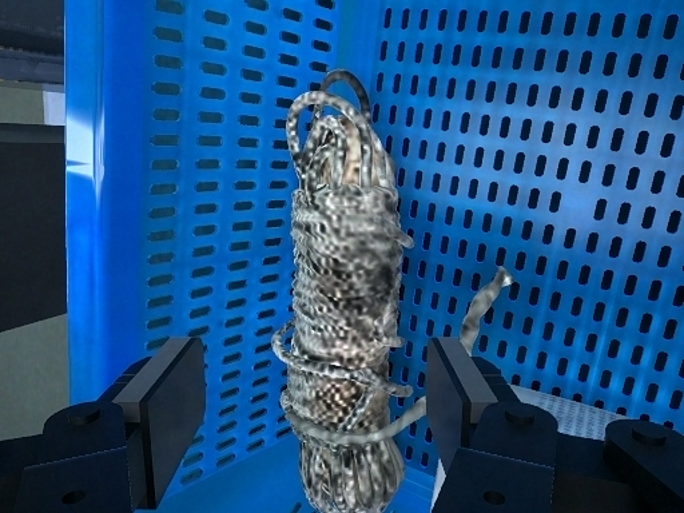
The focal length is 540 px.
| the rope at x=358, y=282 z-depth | 196 mm |
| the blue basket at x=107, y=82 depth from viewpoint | 149 mm |
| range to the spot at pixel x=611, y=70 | 182 mm |
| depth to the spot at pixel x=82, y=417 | 87 mm |
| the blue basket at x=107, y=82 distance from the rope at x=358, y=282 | 103 mm |
